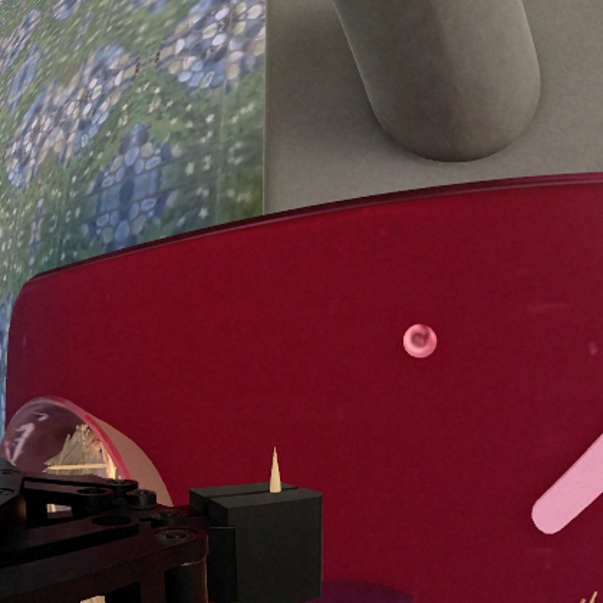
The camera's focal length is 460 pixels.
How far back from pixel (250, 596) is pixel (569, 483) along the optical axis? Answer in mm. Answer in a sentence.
Pixel (569, 483) is farther by 59 mm.
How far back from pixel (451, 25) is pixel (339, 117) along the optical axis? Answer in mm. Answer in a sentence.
Pixel (339, 117) is farther by 145 mm.
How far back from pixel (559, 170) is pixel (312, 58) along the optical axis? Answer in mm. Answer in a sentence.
Pixel (312, 58) is farther by 145 mm.
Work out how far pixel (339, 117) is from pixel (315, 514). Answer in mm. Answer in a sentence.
It's about 449 mm.
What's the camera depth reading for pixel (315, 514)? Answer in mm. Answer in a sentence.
It's roughly 67 mm from the lens.
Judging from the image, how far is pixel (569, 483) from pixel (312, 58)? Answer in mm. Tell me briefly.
Estimated: 505 mm.
